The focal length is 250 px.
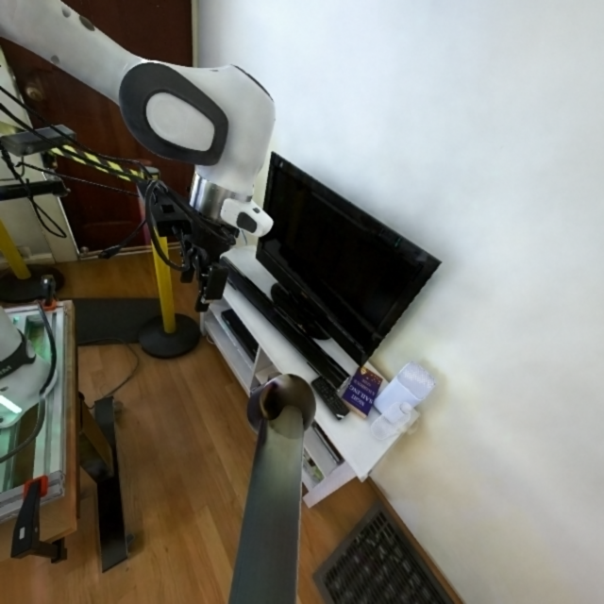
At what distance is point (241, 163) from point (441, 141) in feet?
2.12

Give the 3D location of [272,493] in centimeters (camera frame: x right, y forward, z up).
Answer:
(-1.5, 13.0, -9.7)

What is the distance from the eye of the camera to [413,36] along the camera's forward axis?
0.69m

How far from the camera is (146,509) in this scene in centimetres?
104.5

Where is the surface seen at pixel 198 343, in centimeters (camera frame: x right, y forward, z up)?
(-67.5, 166.4, -26.8)

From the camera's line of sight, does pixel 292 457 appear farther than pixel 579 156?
No

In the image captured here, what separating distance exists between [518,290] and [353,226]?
1.598ft

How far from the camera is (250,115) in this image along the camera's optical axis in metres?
0.32

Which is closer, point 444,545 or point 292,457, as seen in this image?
point 292,457

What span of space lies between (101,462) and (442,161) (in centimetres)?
143.5

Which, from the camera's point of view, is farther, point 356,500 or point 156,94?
point 356,500

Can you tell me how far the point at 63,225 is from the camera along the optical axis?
1699 millimetres

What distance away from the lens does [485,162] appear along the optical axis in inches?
25.38

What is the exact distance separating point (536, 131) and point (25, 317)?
4.361ft

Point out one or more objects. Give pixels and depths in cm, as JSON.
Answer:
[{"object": "clear plastic bottle", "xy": [397, 416], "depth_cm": 76.1}, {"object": "purple book", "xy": [360, 395], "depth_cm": 94.0}, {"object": "black television", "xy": [355, 288], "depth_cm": 92.4}, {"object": "black soundbar", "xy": [322, 363], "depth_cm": 95.4}, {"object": "black remote control", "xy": [325, 392], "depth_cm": 91.3}]

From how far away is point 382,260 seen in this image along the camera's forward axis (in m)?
0.81

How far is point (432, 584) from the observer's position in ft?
3.65

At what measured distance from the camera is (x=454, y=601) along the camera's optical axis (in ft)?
3.57
